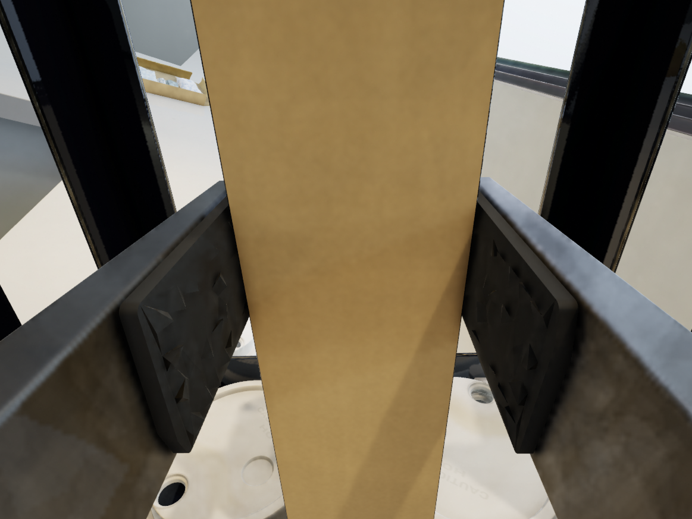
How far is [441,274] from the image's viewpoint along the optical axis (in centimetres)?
6.8

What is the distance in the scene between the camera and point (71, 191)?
0.456ft

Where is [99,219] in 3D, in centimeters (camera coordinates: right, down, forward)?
(-9.6, -1.6, 15.2)

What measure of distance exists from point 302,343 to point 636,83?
147 mm

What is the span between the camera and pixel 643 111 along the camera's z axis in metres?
0.129

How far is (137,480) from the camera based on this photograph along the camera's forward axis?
0.140ft

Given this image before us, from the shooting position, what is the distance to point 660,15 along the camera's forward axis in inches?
4.79

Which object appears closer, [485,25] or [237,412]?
[485,25]

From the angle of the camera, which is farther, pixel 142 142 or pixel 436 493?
pixel 142 142

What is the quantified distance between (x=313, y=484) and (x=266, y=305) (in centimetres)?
5.6

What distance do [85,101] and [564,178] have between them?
0.629 ft

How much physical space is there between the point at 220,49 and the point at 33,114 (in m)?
0.883

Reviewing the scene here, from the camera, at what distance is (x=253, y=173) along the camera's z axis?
6.1 centimetres

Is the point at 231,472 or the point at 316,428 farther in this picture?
the point at 231,472

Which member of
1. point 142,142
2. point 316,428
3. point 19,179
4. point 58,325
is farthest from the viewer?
point 19,179

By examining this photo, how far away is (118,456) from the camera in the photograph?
0.040 m

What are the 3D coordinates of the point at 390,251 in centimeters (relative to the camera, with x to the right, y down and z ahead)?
(0.8, -0.1, 6.6)

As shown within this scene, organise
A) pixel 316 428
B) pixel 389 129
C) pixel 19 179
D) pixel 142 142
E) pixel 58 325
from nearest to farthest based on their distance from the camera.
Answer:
1. pixel 58 325
2. pixel 389 129
3. pixel 316 428
4. pixel 142 142
5. pixel 19 179

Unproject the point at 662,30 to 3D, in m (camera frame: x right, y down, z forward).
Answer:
(0.102, -0.074, 0.121)

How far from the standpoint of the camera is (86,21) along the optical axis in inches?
5.50

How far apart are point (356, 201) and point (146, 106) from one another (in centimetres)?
13.0

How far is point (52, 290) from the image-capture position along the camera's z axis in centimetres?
33.9

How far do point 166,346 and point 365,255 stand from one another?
0.113 ft
